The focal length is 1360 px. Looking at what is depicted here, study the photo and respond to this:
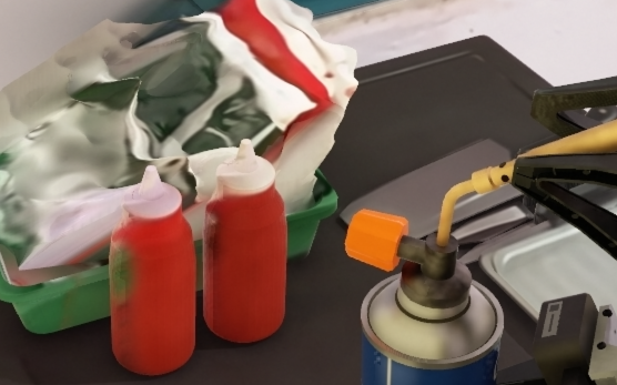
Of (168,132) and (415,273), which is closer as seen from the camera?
(415,273)

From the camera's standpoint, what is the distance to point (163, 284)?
0.835 metres

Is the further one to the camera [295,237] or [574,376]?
[295,237]

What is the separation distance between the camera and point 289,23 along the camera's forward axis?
1.010 m

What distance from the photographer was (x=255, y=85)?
0.956 m

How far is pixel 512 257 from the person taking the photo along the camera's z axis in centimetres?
95.9

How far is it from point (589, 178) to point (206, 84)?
0.463 m

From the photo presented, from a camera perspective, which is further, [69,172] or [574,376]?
[69,172]

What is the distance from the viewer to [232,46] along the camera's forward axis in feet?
3.241

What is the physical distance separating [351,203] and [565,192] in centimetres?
45.2

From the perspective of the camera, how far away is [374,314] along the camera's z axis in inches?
25.61

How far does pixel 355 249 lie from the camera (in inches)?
24.88

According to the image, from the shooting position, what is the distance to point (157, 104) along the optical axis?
97.1 cm

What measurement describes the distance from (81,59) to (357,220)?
0.453m

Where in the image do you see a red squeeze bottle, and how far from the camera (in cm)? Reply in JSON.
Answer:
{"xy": [261, 249], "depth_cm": 85.8}

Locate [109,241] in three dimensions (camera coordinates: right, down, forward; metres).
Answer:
(-0.136, 0.033, 0.923)

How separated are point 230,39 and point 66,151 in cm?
14.9

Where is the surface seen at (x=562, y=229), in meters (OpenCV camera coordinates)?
(0.180, 0.026, 0.981)
